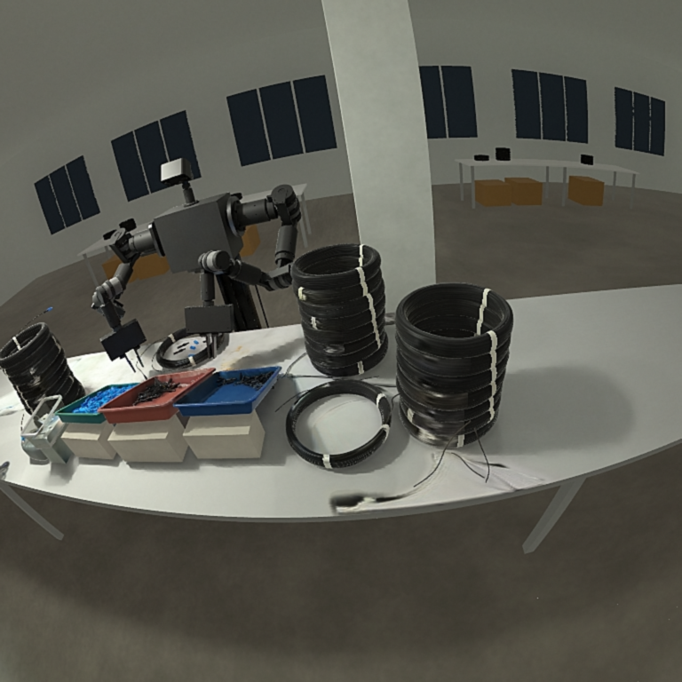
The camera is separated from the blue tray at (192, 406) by 78.6 centimetres.
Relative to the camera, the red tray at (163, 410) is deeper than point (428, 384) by 12.2 centimetres.
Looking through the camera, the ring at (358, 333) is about 93.6 centimetres away.
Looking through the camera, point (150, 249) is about 131.1 centimetres away.
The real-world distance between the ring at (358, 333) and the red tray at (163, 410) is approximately 54.9 centimetres.
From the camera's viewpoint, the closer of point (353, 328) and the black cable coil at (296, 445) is the black cable coil at (296, 445).
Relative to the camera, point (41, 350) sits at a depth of 89.5 centimetres.
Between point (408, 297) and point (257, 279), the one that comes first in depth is point (408, 297).
